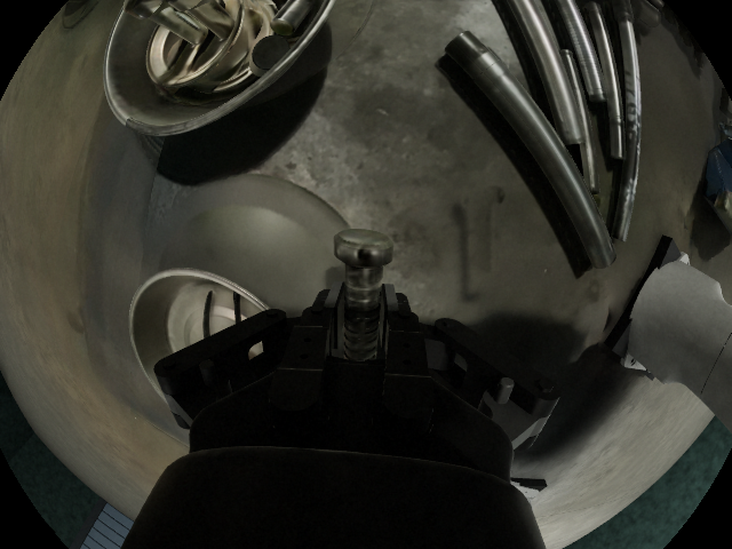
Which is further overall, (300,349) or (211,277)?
(211,277)

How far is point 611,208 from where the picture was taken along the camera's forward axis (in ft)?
0.706

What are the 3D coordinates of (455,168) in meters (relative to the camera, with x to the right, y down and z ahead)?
(0.076, -0.090, 0.217)

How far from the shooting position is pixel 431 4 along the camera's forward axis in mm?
163

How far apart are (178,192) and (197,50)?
5.58 inches

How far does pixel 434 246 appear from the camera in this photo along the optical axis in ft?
0.788

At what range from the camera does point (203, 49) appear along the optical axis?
0.519 feet

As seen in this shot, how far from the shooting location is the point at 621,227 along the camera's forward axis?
203 millimetres

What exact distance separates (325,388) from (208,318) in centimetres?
24.3

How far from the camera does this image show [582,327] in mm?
263

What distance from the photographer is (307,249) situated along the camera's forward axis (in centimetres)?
24.6

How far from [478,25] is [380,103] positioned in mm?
129

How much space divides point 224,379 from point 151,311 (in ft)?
0.854

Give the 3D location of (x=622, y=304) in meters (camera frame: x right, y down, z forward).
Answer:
(0.332, 0.039, 0.251)

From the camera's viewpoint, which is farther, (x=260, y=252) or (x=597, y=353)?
(x=597, y=353)

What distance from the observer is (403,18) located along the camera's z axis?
171 millimetres

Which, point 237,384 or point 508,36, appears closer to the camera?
point 237,384

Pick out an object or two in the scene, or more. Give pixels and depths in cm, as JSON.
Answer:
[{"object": "threaded metal bolt", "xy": [366, 262], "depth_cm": 12.7}, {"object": "ribbed metal shaft", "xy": [580, 49], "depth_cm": 14.9}, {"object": "thin metal rod", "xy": [619, 150], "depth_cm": 17.9}]
